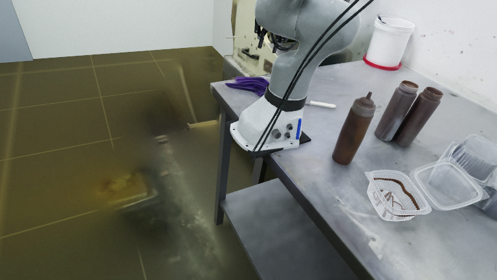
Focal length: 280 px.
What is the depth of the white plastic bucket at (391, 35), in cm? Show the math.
True size ≈ 25.8 cm
Edges: (380, 65), (397, 17)
Size in pixels = √((397 - 380)² + (65 - 17)²) = 51 px
Distance = focal length · true size / size in pixels = 280 · 25.8 / 51 = 141.6 cm
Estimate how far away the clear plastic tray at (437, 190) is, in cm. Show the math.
True size ≈ 23.4 cm
Edges: (370, 199), (474, 180)
Size in pixels = √((474 - 370)² + (199 - 180)²) = 106 px
Distance = focal length · true size / size in pixels = 280 · 23.4 / 106 = 61.8 cm
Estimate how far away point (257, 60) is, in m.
1.53
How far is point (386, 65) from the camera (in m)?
1.36
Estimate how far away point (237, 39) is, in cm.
167.8
